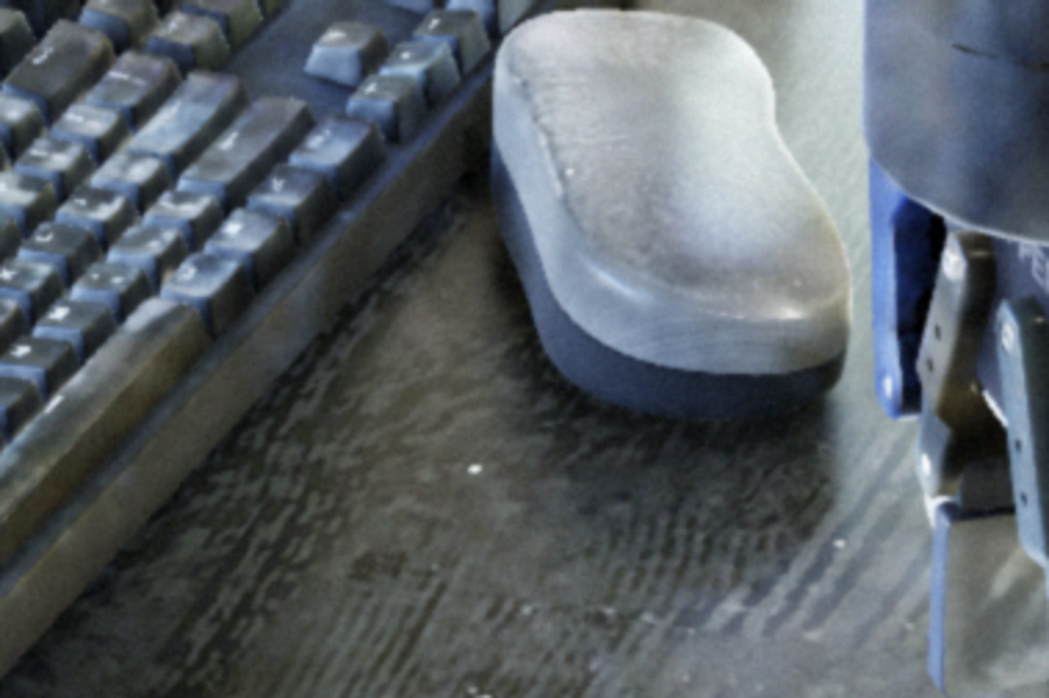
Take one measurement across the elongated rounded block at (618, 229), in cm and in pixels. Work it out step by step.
Actual size ≈ 7.5 cm
Endpoints: (517, 267), (796, 164)
Apparent size = √((796 − 517)² + (267 − 164)²) = 297 px
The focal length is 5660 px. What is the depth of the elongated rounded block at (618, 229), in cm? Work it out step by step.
Distance from the camera = focal length × actual size ÷ apparent size = 5660 × 7.5 ÷ 297 = 142.9 cm
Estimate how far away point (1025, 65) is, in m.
0.876
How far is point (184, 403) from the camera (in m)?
1.344
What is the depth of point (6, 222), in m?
1.380
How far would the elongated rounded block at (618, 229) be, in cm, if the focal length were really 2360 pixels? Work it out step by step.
Distance from the camera = focal length × actual size ÷ apparent size = 2360 × 7.5 ÷ 297 = 59.6 cm
